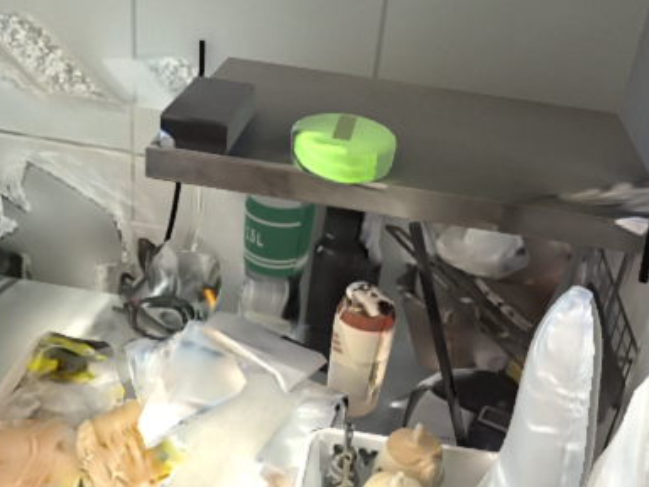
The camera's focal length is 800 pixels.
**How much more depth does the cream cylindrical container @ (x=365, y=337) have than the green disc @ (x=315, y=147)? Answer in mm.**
251 mm

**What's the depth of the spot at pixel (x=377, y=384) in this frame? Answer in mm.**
986 mm

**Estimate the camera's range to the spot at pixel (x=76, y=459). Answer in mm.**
882 mm

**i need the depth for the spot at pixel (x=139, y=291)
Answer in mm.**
1065 mm

